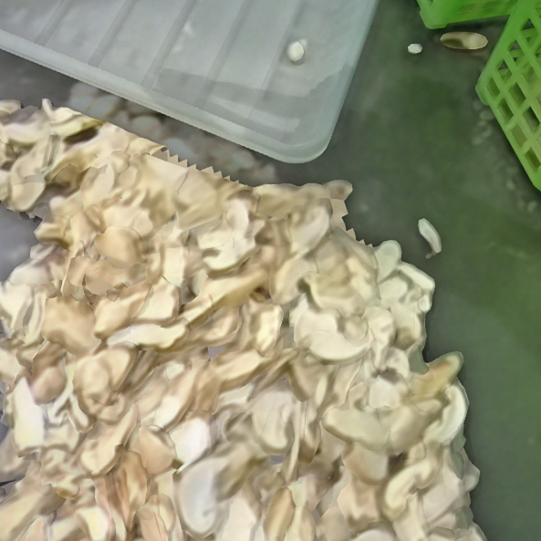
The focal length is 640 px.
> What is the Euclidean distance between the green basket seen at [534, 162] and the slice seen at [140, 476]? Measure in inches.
about 10.8 inches
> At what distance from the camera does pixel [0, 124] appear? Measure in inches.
about 12.2 inches
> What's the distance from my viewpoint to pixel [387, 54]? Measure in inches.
about 15.3 inches
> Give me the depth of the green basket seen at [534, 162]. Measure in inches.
about 14.5 inches
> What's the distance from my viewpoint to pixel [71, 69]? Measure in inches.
about 12.1 inches
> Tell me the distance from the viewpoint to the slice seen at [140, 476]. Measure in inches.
about 9.7 inches
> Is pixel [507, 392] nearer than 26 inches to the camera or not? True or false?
true
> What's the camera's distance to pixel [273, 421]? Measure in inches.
about 10.7 inches
